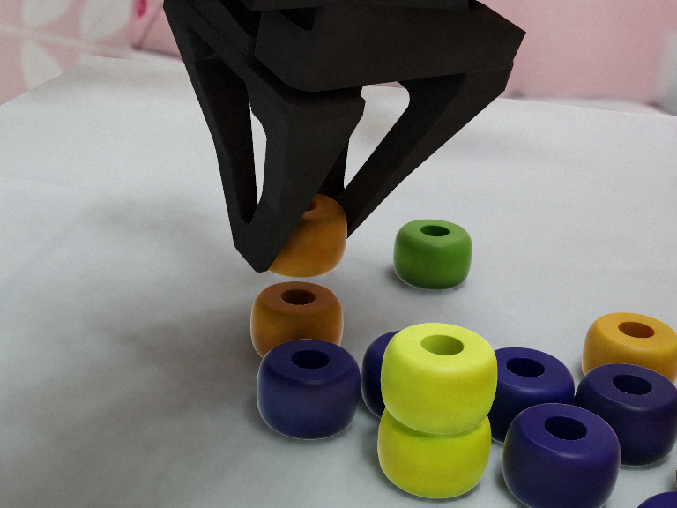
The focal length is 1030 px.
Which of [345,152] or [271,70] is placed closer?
[271,70]

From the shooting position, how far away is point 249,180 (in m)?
0.291

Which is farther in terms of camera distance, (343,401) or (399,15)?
(343,401)

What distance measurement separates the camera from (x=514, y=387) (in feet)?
0.893

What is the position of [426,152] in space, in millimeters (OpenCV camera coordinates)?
(24, -28, 285)

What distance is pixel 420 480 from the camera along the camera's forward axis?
251mm

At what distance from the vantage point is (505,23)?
10.29 inches

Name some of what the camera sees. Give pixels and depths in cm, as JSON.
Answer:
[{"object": "yellow bead", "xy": [421, 392], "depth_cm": 24.2}, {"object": "green bead", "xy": [422, 267], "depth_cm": 36.2}, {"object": "dark blue bead", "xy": [581, 463], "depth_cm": 24.4}]

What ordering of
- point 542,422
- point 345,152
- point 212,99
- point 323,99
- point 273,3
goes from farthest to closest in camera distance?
point 345,152 → point 212,99 → point 542,422 → point 323,99 → point 273,3

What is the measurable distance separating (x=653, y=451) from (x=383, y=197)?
10.2 cm

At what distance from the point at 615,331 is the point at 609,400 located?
1.62 inches

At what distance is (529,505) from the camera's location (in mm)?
252

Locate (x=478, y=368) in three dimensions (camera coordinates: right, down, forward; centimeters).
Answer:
(3.3, 2.7, 24.4)

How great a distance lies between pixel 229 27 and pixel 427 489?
0.399 feet

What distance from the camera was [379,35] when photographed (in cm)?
23.6

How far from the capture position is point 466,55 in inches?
10.10

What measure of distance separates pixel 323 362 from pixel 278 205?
4.7 centimetres

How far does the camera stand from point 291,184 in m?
0.256
